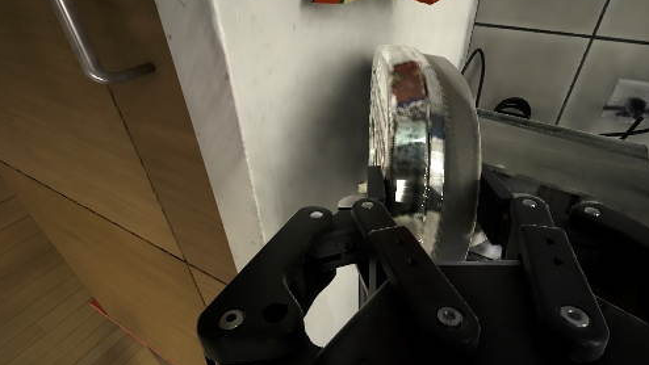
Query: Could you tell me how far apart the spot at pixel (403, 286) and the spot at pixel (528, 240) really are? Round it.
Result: Approximately 4 centimeters.
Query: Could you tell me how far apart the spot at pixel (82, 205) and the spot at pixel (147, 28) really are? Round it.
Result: Approximately 42 centimeters.
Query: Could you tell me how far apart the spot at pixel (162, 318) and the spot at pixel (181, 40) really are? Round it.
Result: Approximately 67 centimeters.
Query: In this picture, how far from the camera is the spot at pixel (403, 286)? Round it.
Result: The depth is 8 centimeters.
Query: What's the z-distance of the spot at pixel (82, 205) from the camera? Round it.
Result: About 54 centimeters.
